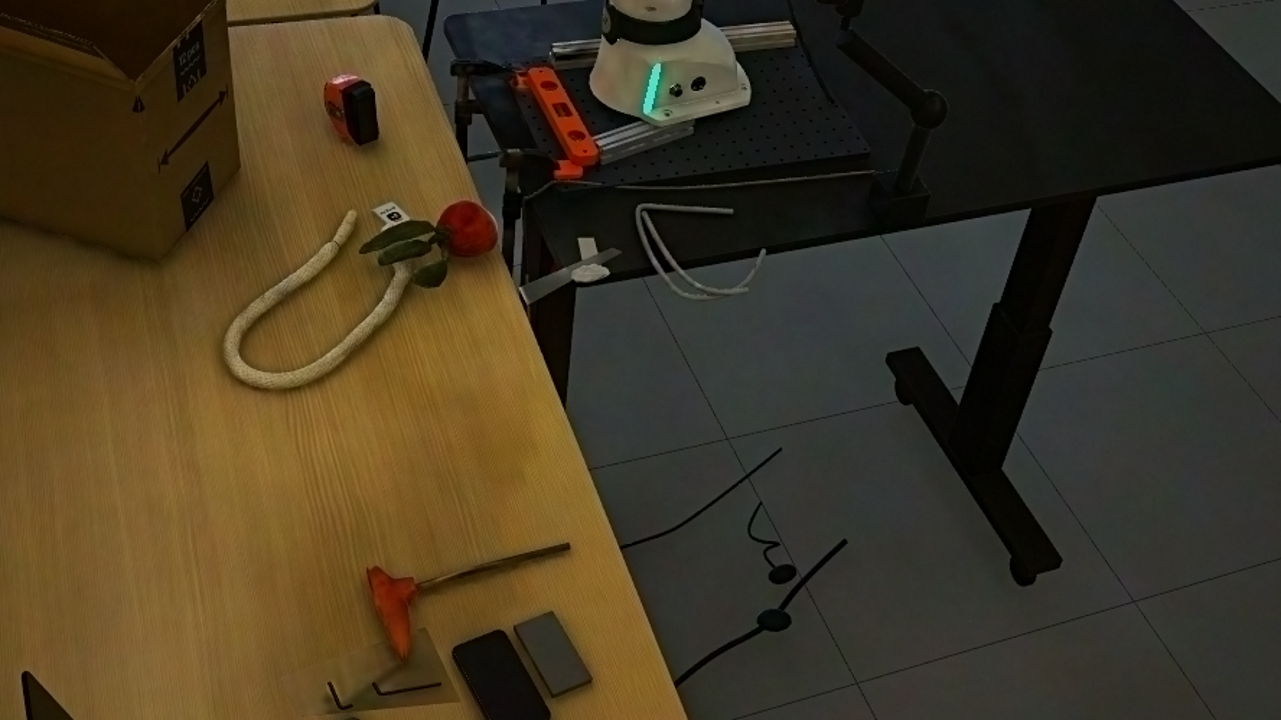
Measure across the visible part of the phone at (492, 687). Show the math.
Actual size ≈ 5.7 cm
Opposite edges: (474, 698), (526, 670)
Size in pixels = √((526 − 474)² + (698 − 670)²) = 59 px
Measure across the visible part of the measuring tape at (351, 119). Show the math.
Actual size ≈ 8.9 cm
Opposite edges: (347, 75), (354, 142)
Size in pixels = √((354 − 347)² + (142 − 75)²) = 67 px
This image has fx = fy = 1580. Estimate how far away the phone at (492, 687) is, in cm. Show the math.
Depth = focal length × actual size / size in pixels = 1580 × 5.7 / 59 = 152.6 cm
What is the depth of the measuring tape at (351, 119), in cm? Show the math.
Depth = focal length × actual size / size in pixels = 1580 × 8.9 / 67 = 209.9 cm
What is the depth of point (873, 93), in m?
2.328
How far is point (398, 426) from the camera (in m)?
1.766
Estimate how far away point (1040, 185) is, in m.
2.218
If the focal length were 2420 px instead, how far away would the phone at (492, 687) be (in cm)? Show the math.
Depth = focal length × actual size / size in pixels = 2420 × 5.7 / 59 = 233.8 cm
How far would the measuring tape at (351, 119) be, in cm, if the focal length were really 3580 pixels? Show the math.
Depth = focal length × actual size / size in pixels = 3580 × 8.9 / 67 = 475.6 cm
